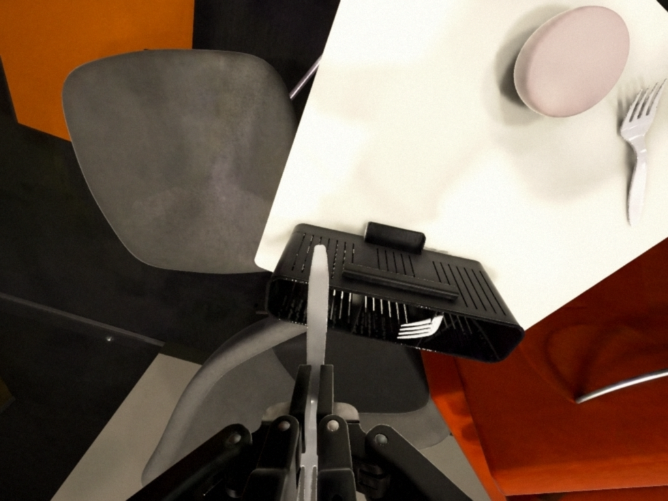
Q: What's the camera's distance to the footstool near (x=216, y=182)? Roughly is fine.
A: around 60 cm
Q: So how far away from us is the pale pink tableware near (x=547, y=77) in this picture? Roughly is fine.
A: around 22 cm
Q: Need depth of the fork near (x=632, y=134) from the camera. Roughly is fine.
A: around 27 cm
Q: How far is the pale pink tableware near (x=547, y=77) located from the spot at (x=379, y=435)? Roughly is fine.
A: around 28 cm
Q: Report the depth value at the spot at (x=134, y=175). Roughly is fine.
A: around 60 cm
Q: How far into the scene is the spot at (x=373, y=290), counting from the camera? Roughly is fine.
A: around 27 cm
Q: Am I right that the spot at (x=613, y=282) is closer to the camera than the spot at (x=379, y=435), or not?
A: no
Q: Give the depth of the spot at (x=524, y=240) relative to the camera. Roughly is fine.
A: around 34 cm
